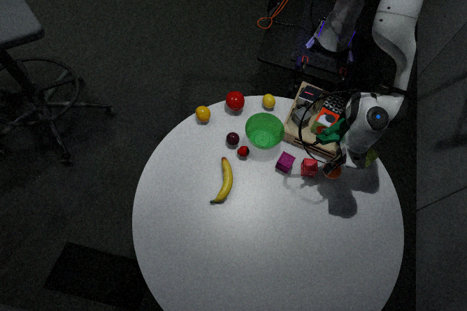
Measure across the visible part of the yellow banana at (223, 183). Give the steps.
True size ≈ 14.9 cm
Opposite edges: (218, 201), (229, 163)
Size in pixels = √((229 − 218)² + (201 − 163)²) = 40 px
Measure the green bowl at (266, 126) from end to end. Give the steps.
True size ≈ 15.0 cm
Opposite edges: (250, 117), (277, 144)
Size in pixels = √((277 − 250)² + (144 − 117)²) = 38 px
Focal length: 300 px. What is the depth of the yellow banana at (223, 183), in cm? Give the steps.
Depth = focal length × true size / size in pixels = 300 × 14.9 / 40 = 111.8 cm
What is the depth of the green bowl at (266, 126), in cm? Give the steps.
Depth = focal length × true size / size in pixels = 300 × 15.0 / 38 = 118.4 cm
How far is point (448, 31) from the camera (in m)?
2.264
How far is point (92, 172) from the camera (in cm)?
178.4
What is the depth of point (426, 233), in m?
1.859
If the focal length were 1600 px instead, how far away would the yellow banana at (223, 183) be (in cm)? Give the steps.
Depth = focal length × true size / size in pixels = 1600 × 14.9 / 40 = 596.0 cm
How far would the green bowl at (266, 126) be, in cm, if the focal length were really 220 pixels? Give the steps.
Depth = focal length × true size / size in pixels = 220 × 15.0 / 38 = 86.8 cm
